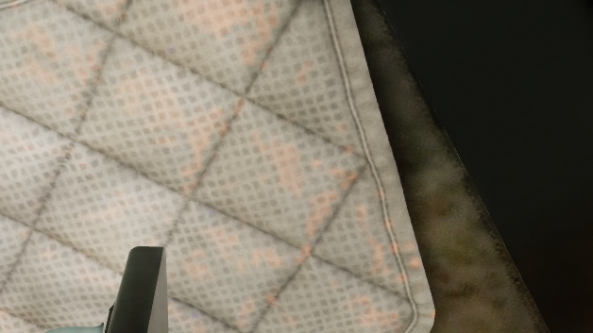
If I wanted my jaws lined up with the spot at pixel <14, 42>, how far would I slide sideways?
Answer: 0.108 m left, approximately.
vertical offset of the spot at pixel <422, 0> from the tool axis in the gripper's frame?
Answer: It's 0.038 m up in the gripper's frame.
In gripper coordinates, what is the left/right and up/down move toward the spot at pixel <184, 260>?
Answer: The gripper should go 0.050 m left and 0.071 m down.
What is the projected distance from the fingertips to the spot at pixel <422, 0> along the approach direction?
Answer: 0.121 m along the approach axis.
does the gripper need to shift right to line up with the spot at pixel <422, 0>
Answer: Yes
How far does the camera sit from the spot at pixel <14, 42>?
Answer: It's roughly 0.296 m from the lens.
